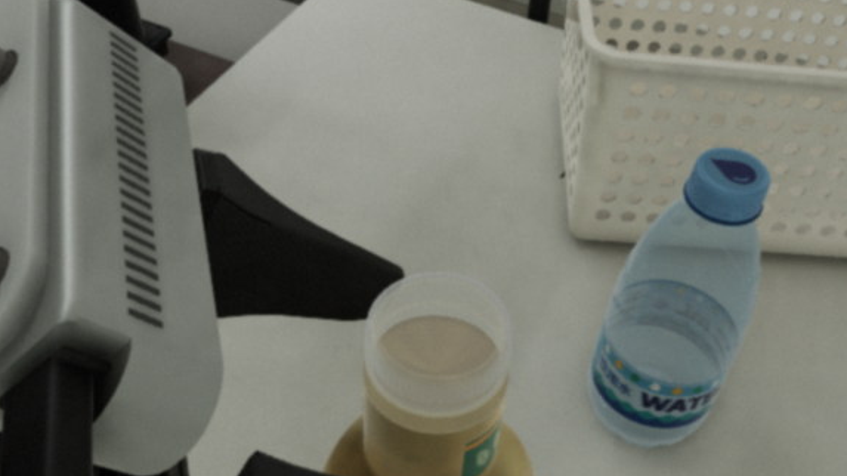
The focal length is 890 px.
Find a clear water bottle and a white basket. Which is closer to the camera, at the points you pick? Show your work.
Clear water bottle: at (694, 339), depth ≈ 38.8 cm
White basket: at (787, 124), depth ≈ 47.3 cm
Compare the depths: 38.8 < 47.3
Answer: clear water bottle
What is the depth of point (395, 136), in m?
0.604
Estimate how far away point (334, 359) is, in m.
0.477
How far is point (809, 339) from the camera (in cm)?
51.7
